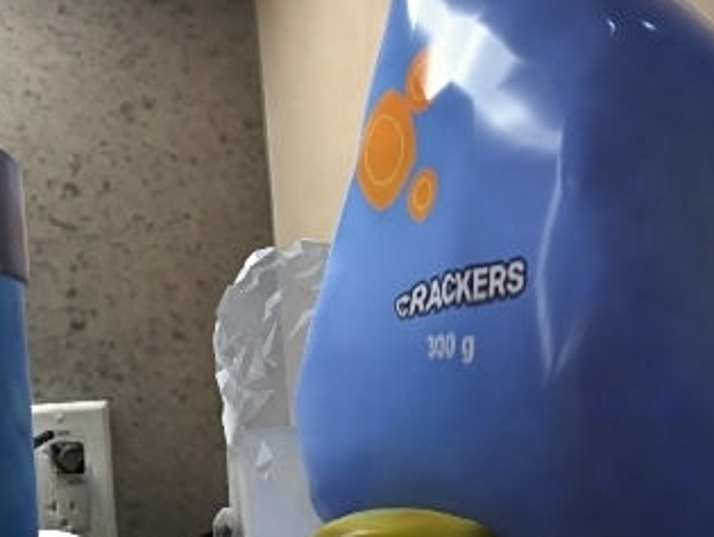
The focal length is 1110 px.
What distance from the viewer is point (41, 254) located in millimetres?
771

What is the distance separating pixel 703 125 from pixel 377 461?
0.108m

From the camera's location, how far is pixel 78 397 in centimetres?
76.7

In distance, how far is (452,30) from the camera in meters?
0.275

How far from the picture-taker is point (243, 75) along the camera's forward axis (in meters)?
0.857

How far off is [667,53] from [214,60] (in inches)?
25.41

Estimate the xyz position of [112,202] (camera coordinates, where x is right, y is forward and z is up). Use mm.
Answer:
(-177, 799, 48)

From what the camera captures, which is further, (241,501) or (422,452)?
(241,501)

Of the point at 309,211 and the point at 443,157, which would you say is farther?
the point at 309,211

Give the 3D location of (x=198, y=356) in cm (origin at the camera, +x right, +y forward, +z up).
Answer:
(-11.7, 81.0, -6.5)

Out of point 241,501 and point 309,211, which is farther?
point 309,211

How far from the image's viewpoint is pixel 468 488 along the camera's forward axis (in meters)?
0.246

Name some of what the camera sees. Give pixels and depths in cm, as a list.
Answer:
- blue snack bag (529, 257): 24.1 cm

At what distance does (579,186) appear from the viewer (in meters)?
0.234

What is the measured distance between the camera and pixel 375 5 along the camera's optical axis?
2.270 feet

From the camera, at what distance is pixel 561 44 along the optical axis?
9.57 inches

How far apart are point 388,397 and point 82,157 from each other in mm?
567

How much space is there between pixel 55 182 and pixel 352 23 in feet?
0.779
